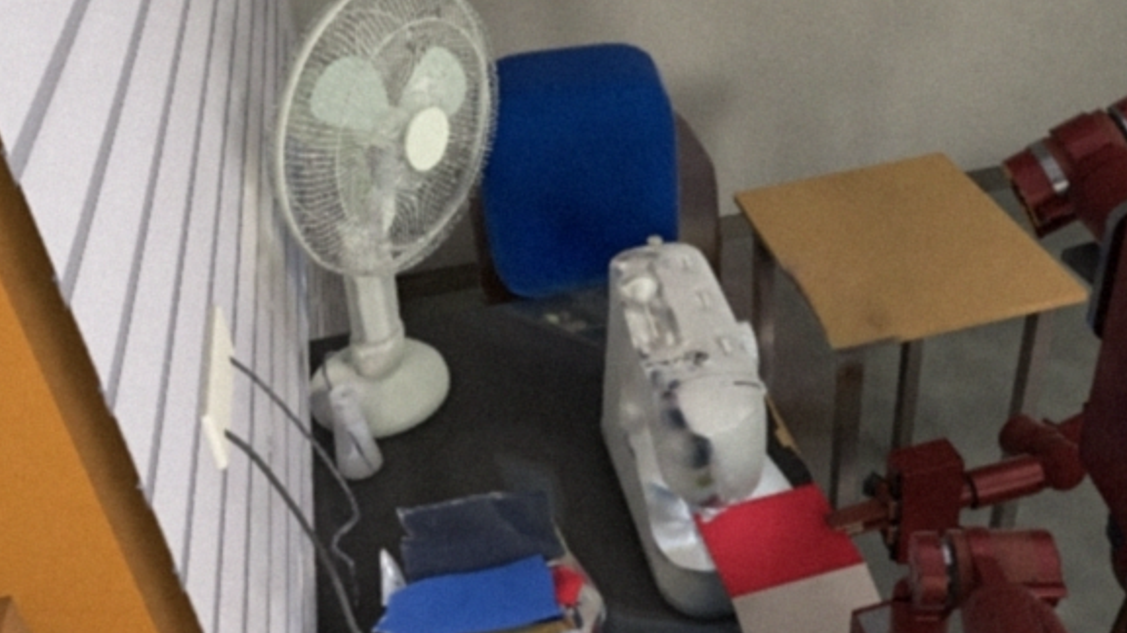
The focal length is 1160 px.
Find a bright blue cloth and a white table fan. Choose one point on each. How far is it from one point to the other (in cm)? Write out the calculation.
Bright blue cloth: at (440, 618), depth ≈ 118.6 cm
White table fan: at (321, 98), depth ≈ 134.9 cm
Offset across the image ≈ 57.7 cm
Depth offset = 134.9 - 118.6 = 16.3 cm
Total distance = √(offset across the image² + depth offset²) = √(57.7² + 16.3²) = 60.0 cm
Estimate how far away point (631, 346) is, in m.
1.348
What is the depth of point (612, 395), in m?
1.517
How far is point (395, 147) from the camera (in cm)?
145.1
